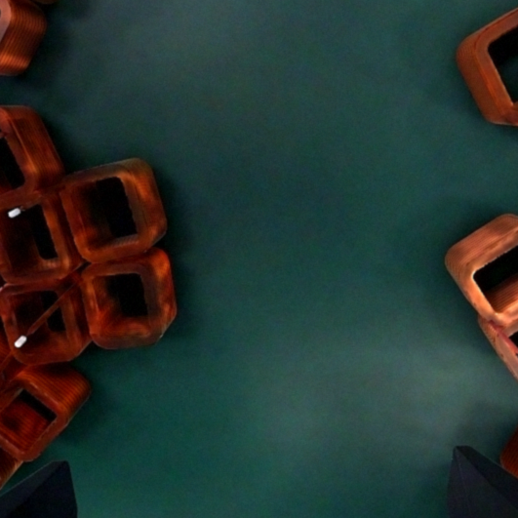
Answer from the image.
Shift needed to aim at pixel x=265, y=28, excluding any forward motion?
right 0 mm / up 77 mm
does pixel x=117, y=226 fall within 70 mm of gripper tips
no
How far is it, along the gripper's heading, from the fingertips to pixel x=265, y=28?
119 mm
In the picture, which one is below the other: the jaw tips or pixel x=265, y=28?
the jaw tips
